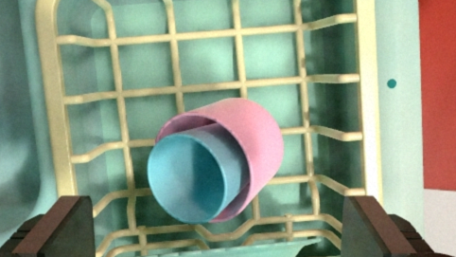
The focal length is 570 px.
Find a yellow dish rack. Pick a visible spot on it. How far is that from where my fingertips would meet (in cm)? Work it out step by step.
Where the fingertips would meet: at (217, 231), depth ~ 14.9 cm
Yellow dish rack: at (366, 85), depth ~ 23.9 cm
Ahead = object depth - fingertip depth = 23.9 - 14.9 = 9.0 cm
Right of the fingertips ~ 6.1 cm
Down from the fingertips ~ -4.8 cm
Distance = sqrt(ahead**2 + right**2 + down**2) = sqrt(9.0**2 + 6.1**2 + (-4.8)**2) = 11.9 cm
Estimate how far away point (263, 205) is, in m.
0.291
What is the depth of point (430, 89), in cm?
36.0
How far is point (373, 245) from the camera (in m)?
0.118
